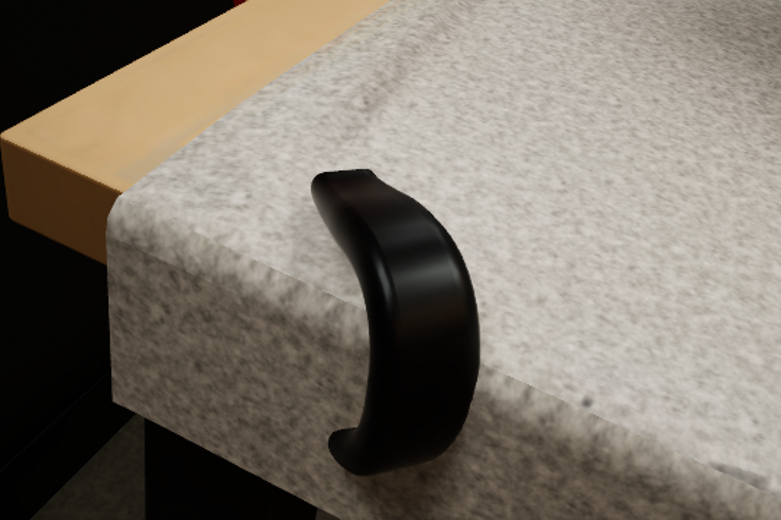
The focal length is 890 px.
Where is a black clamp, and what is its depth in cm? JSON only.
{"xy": [433, 370], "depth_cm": 18.4}
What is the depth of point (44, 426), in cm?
92.0
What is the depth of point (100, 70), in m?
0.788
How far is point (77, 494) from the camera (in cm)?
99.2
